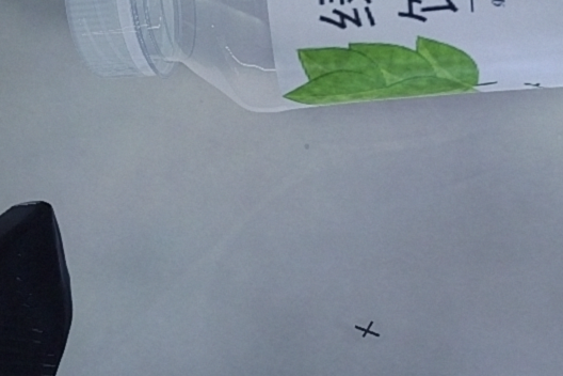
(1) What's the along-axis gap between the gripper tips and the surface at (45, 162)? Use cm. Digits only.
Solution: 11.3
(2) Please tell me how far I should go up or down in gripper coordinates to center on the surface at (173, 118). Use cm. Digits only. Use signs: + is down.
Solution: +3.4
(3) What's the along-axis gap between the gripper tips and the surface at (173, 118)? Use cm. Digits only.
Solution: 11.3
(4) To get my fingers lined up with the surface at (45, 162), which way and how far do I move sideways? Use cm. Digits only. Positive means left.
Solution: +9.0
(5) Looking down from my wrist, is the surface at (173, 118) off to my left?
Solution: yes
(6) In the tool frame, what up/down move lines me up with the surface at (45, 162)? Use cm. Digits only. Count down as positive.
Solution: +5.0
